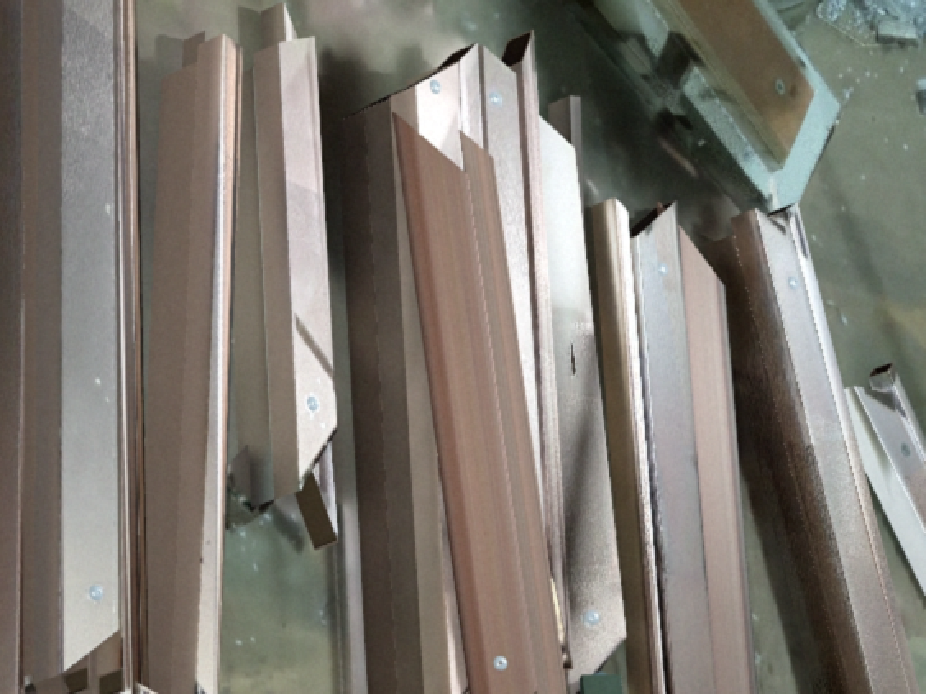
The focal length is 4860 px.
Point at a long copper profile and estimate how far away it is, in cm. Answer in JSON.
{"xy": [834, 593], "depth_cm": 297.4}
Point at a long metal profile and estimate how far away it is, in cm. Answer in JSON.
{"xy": [187, 166], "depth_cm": 274.0}
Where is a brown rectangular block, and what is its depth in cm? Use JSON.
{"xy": [770, 110], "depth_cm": 305.2}
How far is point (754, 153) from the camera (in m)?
3.054
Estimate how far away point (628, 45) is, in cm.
300.7
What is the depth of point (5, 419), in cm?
258.8
